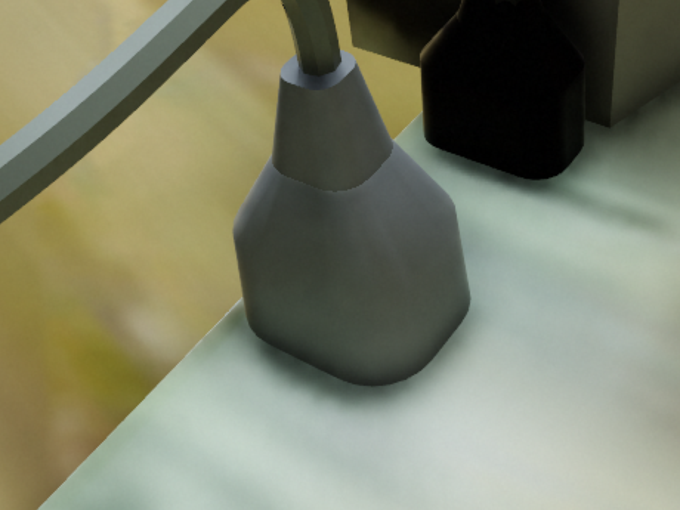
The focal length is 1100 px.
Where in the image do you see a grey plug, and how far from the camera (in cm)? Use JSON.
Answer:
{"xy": [303, 231], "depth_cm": 11.6}

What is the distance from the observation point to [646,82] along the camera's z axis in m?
0.151

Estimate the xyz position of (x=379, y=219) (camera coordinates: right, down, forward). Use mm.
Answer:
(4, -4, 114)

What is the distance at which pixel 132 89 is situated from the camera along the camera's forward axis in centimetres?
7.8

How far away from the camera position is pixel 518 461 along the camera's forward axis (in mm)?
115

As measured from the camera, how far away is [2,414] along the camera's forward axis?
0.573ft

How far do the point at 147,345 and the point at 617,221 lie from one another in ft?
0.269

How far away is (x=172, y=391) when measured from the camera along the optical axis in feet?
0.420

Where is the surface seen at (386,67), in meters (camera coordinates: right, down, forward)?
(0.010, -0.039, 0.227)

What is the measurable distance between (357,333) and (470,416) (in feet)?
0.051

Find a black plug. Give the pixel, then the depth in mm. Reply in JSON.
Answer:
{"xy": [472, 101], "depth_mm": 142}

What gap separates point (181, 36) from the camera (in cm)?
8.1

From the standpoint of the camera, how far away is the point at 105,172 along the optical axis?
0.214 meters

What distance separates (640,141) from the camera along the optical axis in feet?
0.487

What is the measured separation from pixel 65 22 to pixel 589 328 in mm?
169
